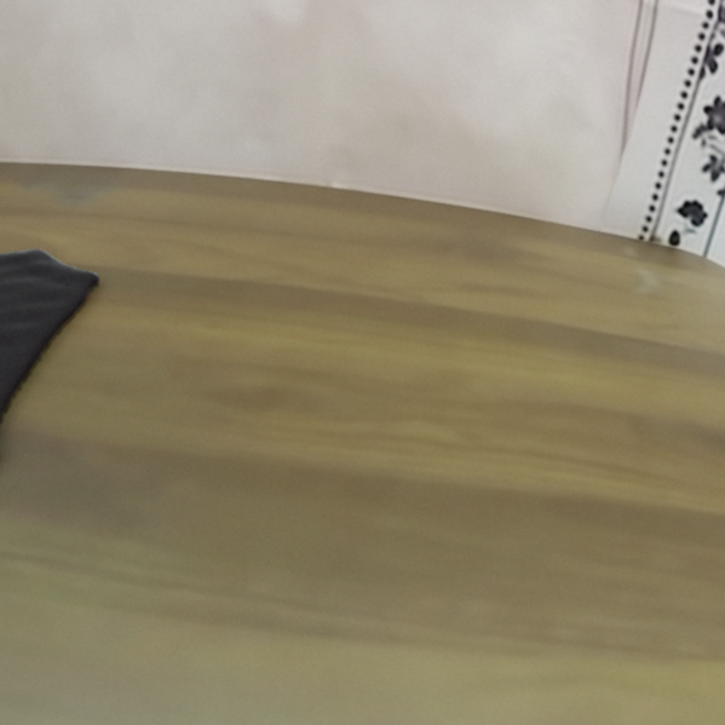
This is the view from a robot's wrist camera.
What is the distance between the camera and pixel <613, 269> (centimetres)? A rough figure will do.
I'd estimate 49cm.
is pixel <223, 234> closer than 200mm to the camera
No.
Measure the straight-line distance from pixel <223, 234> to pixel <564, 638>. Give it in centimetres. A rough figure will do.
Around 32cm, point to point.
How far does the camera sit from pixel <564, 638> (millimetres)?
Depth: 218mm.
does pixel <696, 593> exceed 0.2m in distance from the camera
Yes.
